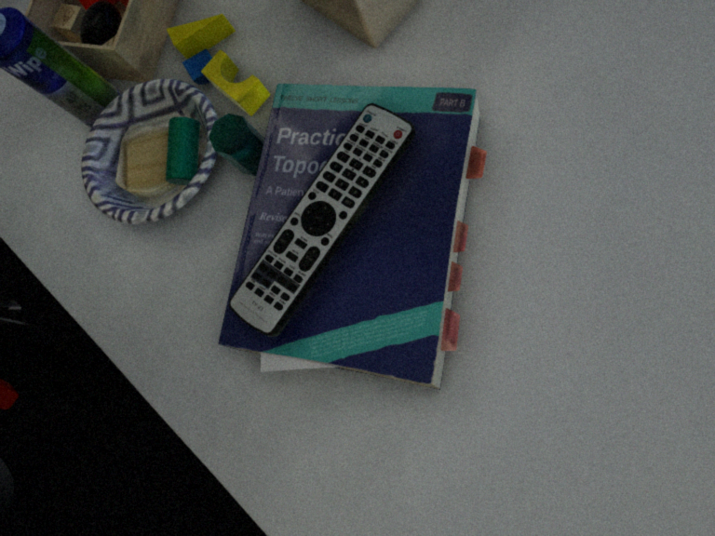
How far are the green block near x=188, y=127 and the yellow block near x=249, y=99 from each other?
About 6.4cm.
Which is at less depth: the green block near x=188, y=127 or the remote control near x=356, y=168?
The remote control.
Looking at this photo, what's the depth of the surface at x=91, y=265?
About 60.2cm.
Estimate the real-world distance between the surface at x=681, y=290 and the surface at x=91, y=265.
About 53.8cm.
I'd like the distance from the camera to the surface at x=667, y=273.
About 45.3cm.
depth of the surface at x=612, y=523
About 42.4cm.
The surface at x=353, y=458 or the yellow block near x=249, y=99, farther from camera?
The yellow block near x=249, y=99.
